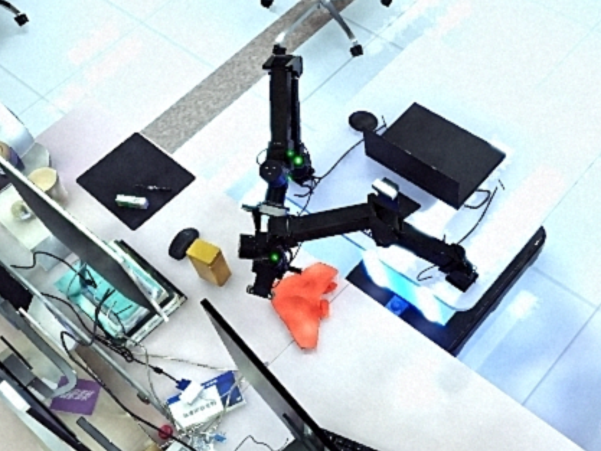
Any idea how far pixel (545, 362) is from the black desk mat located at (154, 163)? I need it in metres. Somewhere around 1.50 metres.
Please estimate how far pixel (366, 110) lies from pixel (140, 369). I need it in metres. Around 1.06 metres.
If you measured from the camera, how much farther would pixel (307, 95) be than pixel (140, 369)? I need it in metres. Estimated 1.50 metres.
Work out how far the black desk mat located at (154, 163) is from the camera's viewpoint. I need it in metres. I'd say 2.47 metres.
Pixel (369, 186) and pixel (545, 362): which one is nearer to the camera? Pixel (369, 186).
What's the camera's distance to pixel (54, 159)? I need it in metres. Approximately 2.55 metres.
